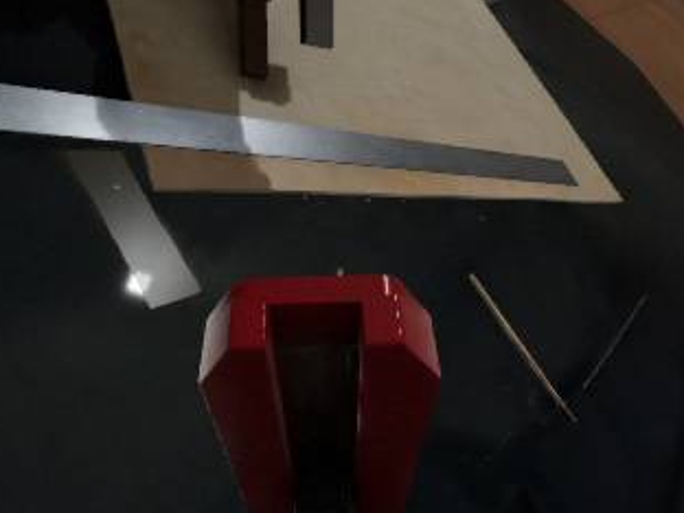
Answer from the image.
Question: how far away is the silver metal ruler at (321, 141) from the camera in this shot
Measure in m. Round it. Tell me briefly.
Answer: I'd say 0.34 meters.

Question: How much distance separates the camera from the red utility knife at (345, 459), in m? Round it. Tell me briefly.
Answer: Roughly 0.10 meters.

Question: The spot at pixel (424, 413) and the spot at pixel (345, 36): which of them is farther from the lens? Tell me briefly.
Answer: The spot at pixel (345, 36) lies farther out.

Question: Does the camera see the spot at pixel (395, 437) from a shorter distance than the spot at pixel (356, 189)?
Answer: yes

Question: What distance is the spot at pixel (259, 371) from the camera at, in m? Round it. Tell me briefly.
Answer: It's roughly 0.07 meters from the lens.

